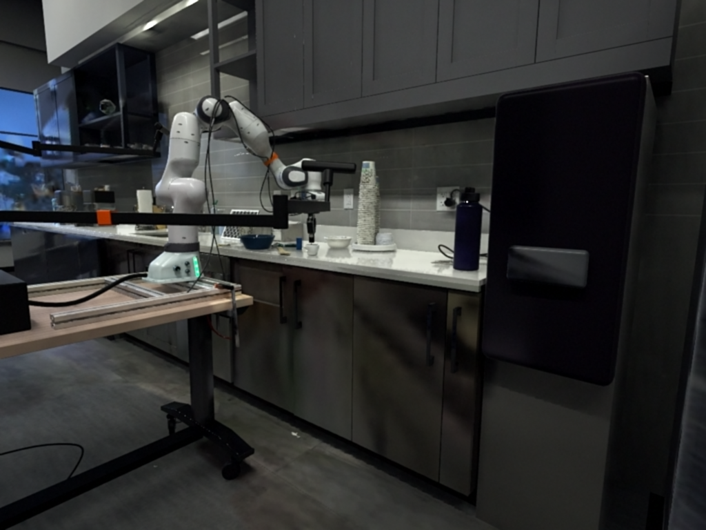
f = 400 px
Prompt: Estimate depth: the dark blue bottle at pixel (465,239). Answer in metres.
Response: 1.40m

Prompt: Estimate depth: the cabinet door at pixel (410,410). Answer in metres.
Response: 1.48m

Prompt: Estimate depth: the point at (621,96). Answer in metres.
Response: 0.97m

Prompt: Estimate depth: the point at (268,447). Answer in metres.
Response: 1.81m

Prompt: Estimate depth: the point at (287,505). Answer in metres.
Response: 1.46m

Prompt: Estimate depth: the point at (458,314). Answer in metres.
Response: 1.29m

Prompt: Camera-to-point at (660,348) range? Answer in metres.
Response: 1.48m

